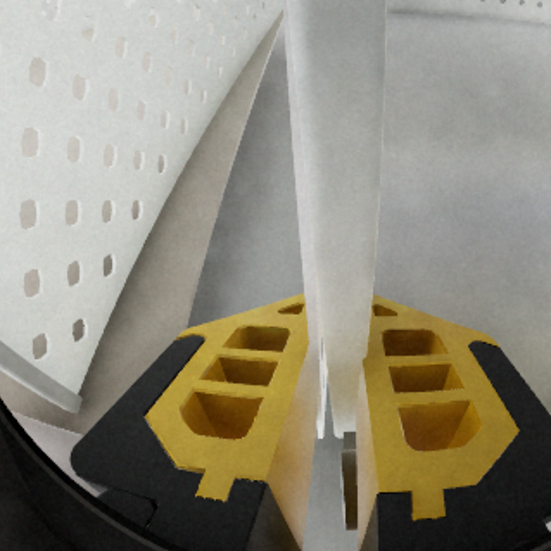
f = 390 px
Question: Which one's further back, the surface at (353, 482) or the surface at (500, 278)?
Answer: the surface at (500, 278)

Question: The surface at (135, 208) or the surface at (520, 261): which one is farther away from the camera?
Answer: the surface at (135, 208)

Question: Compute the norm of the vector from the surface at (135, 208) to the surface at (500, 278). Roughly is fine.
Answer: around 15 cm

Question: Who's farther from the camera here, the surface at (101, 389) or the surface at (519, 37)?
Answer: the surface at (519, 37)

